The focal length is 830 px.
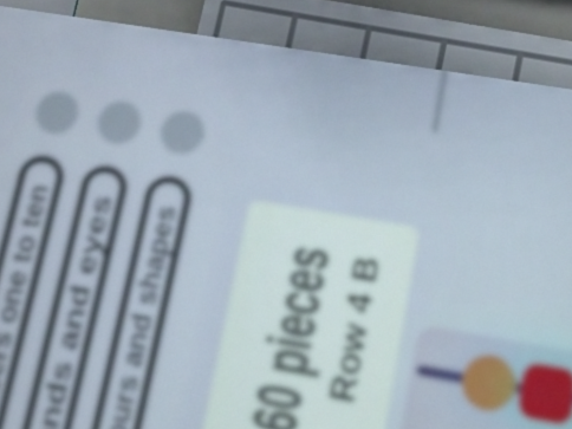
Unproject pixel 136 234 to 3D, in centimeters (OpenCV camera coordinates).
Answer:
(-1.8, 0.2, 10.1)

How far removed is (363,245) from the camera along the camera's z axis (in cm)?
9.6

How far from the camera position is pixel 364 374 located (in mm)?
93

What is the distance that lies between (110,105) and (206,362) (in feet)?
0.11

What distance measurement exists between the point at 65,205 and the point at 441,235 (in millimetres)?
45

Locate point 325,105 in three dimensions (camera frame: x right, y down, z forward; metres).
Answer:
(0.005, -0.013, 0.100)

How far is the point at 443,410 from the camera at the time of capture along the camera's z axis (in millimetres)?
91

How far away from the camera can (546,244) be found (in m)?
0.09

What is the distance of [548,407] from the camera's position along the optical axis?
89 mm

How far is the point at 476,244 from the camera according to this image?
94 mm

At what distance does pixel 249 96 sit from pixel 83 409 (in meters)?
0.04

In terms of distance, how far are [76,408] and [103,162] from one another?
1.15 inches

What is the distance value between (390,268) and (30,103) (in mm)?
49

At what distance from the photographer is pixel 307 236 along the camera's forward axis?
0.10 m

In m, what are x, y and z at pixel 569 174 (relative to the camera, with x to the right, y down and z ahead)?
(0.033, -0.005, 0.094)

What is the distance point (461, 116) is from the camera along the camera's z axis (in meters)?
0.10

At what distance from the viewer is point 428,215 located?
96mm

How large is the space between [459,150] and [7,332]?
0.187ft
